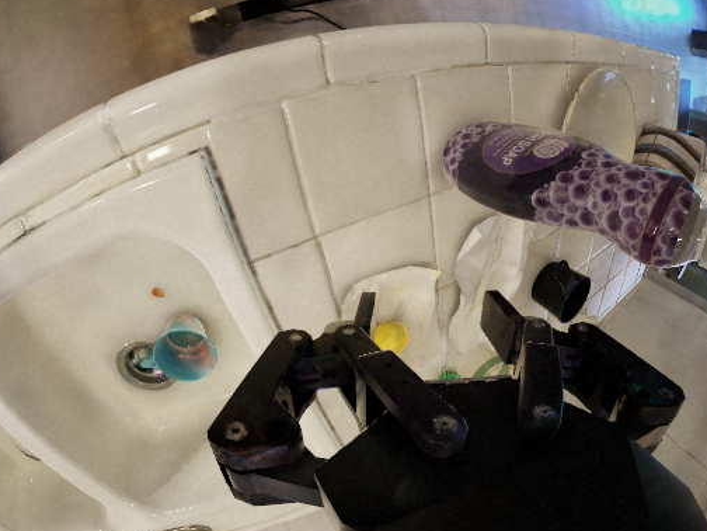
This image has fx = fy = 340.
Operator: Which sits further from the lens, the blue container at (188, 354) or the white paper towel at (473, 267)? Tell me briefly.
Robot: The blue container, it's more distant.
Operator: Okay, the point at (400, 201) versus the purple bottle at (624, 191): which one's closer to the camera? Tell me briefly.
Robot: The purple bottle at (624, 191) is in front.
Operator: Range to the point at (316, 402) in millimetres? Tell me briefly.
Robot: 363 millimeters, roughly.
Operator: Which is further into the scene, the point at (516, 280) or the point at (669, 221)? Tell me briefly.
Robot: The point at (516, 280) lies farther out.
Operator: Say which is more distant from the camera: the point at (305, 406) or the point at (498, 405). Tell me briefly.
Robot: The point at (305, 406), I'd say.
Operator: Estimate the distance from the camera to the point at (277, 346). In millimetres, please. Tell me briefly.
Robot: About 110 millimeters from the camera.
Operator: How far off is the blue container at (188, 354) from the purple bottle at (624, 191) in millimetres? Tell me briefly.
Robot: About 557 millimeters apart.
